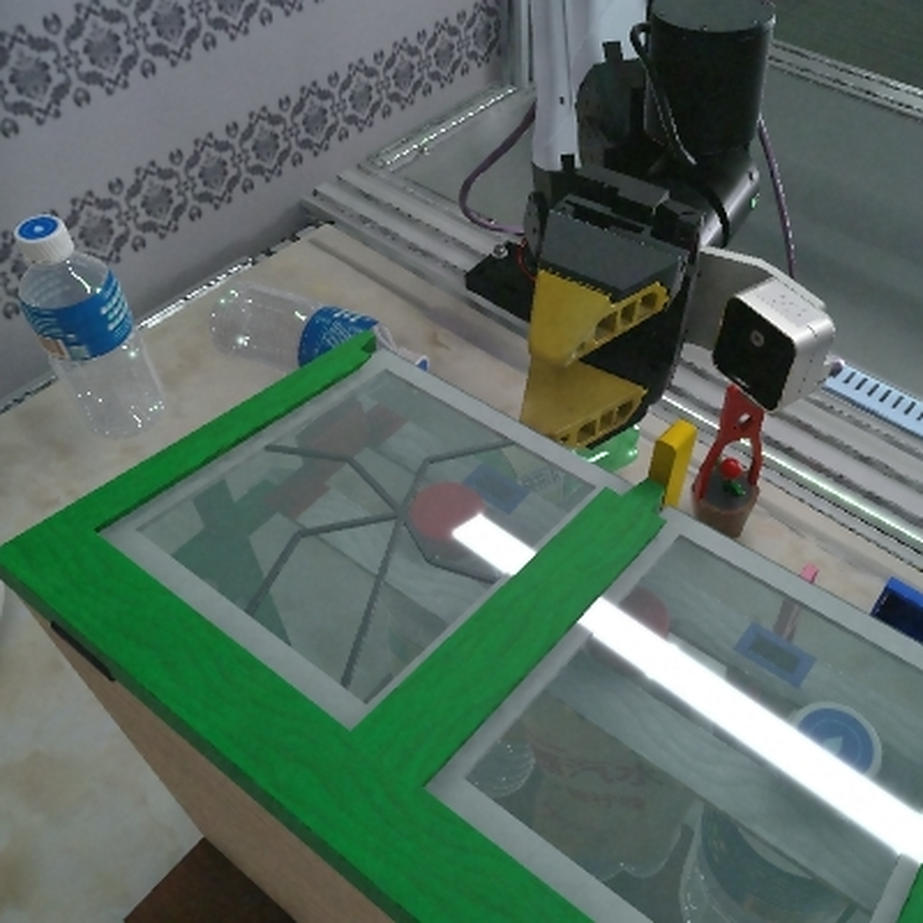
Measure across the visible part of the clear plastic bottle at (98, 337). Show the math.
Physical span ≈ 6.4 cm
Opposite edges: (51, 362), (133, 320)
Apparent span = √((133 − 51)² + (362 − 320)²) = 92 px
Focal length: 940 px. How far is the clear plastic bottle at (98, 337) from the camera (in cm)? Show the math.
Depth = focal length × physical span / apparent span = 940 × 6.4 / 92 = 65.4 cm
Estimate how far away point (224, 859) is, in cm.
47.4
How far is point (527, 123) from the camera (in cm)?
71.5
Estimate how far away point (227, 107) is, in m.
0.823
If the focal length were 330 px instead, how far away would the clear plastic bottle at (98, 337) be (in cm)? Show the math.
Depth = focal length × physical span / apparent span = 330 × 6.4 / 92 = 23.0 cm
